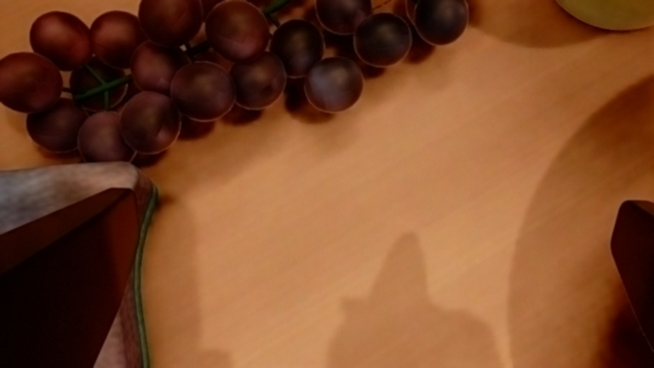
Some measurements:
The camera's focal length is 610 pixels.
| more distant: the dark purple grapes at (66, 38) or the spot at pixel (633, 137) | spot at pixel (633, 137) |
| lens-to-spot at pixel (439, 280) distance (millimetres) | 182 |
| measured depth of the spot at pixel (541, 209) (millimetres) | 188 |
